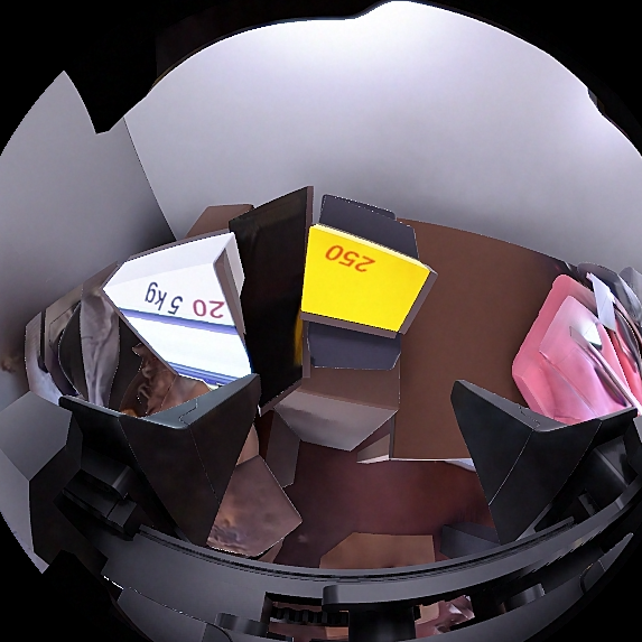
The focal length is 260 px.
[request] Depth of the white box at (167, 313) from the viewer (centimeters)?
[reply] I'd say 23.5 cm.
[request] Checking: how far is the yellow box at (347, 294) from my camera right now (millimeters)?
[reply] It's roughly 288 mm from the lens.
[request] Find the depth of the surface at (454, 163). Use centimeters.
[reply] It's roughly 100.0 cm from the lens.
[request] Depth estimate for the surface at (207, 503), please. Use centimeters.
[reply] I'd say 6.1 cm.
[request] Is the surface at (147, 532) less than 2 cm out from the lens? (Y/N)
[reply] N
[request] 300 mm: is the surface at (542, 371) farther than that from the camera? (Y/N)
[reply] Y
